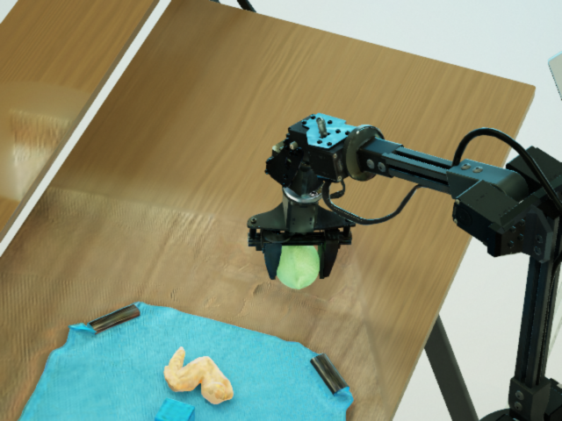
Of the green lime @ (303, 273) and point (180, 49), the one nearer the lens is the green lime @ (303, 273).
Along the camera's viewing axis, the chicken wing @ (216, 380) is 211 cm out.
The estimated distance from the chicken wing @ (216, 380) to the green lime @ (303, 273) is 13 cm.
The depth of point (463, 243) is 229 cm.
Looking through the camera, point (223, 284) is about 223 cm away.
The estimated depth of point (227, 332) from the camera is 218 cm.
Point (455, 262) appears at a camera distance of 227 cm.
